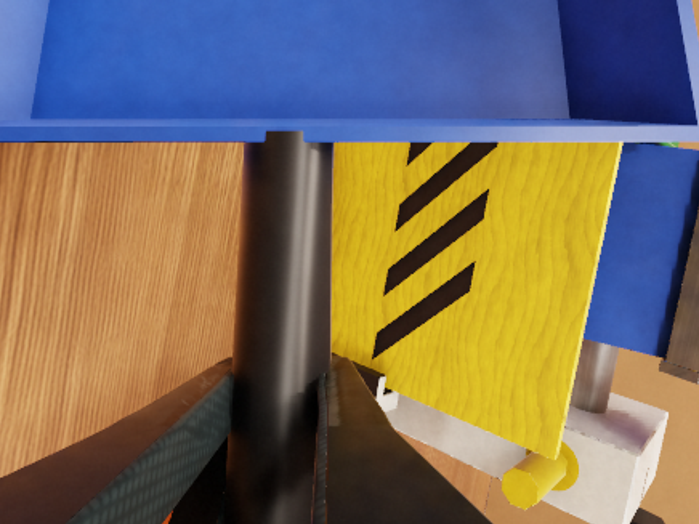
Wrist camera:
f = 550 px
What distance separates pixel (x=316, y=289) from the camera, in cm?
9.1 cm, roughly.
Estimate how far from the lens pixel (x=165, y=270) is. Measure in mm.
Close to 242 mm.
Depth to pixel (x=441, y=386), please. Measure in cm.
Roughly 24.9 cm from the viewpoint.
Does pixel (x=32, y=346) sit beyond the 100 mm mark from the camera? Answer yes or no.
yes
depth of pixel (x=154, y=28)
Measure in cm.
Maybe 12.4 cm.
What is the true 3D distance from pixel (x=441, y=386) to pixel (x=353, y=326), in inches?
About 2.2 in apart.
